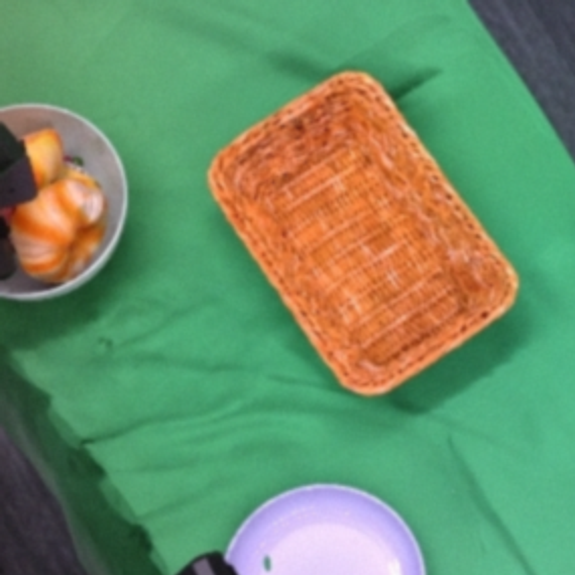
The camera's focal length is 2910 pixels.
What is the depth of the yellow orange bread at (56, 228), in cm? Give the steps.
Real size ≈ 10.7 cm
Edge pixels: (28, 272), (88, 181)
Size in pixels = √((88 − 28)² + (272 − 181)²) = 109 px
Distance from the camera = focal length × real size / size in pixels = 2910 × 10.7 / 109 = 285.7 cm
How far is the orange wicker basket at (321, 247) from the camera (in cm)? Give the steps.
Real size ≈ 29.8 cm
Edge pixels: (276, 111), (446, 352)
Size in pixels = √((446 − 276)² + (352 − 111)²) = 295 px
Distance from the camera = focal length × real size / size in pixels = 2910 × 29.8 / 295 = 294.0 cm
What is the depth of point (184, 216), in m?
2.95
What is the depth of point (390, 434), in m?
2.88
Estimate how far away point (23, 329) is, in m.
2.92
